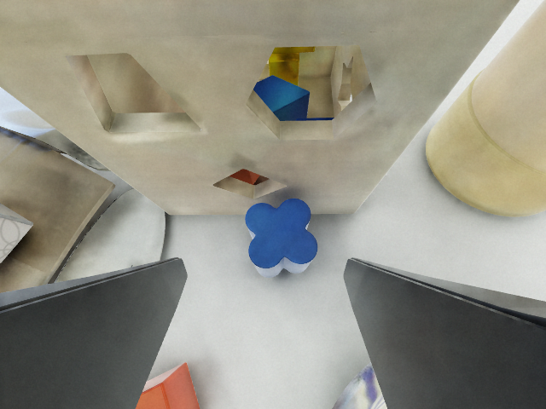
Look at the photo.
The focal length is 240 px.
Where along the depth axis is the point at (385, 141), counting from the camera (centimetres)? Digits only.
9.2

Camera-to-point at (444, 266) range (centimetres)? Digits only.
15.3

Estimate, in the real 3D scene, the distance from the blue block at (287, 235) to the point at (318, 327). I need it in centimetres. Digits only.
6.4

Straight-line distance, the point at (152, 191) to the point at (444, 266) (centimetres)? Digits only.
18.8

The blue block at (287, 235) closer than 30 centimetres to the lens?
Yes

